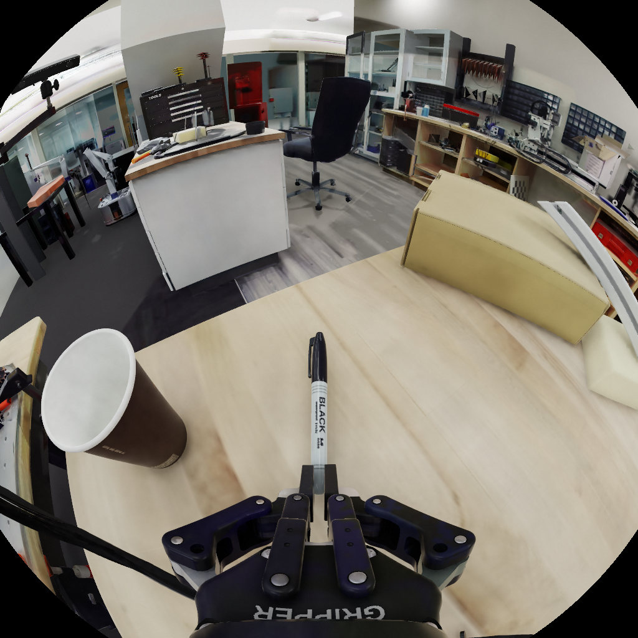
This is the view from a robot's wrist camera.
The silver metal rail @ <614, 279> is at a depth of 19 cm.
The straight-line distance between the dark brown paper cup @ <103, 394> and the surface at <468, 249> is 41 cm.
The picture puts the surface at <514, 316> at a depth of 29 cm.
